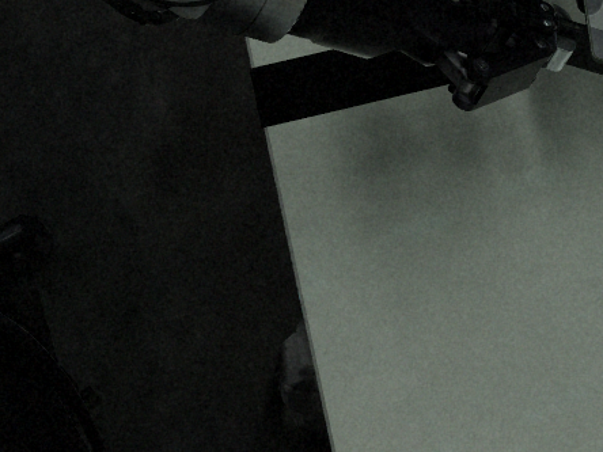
Would you say the spot at (171,422) or the spot at (288,72) is farther from the camera?
The spot at (171,422).
If I drew a straight line from the spot at (171,422) to the spot at (269,59), how long would it be?
0.89 m.
the spot at (163,235) further from lens than the spot at (269,59)
Yep.
What depth does the camera see the spot at (220,211) at?
2.87 m.
Not the pixel distance, the real one: how far is the spot at (196,340) from the spot at (220,211)?
0.15 m.
I'd like the distance from the camera to the spot at (196,340).
2.77 m.
Please give distance of the spot at (173,441) from the spot at (288,72).
0.89 m.
Depth estimate for the spot at (173,441), please.
2.69 m.
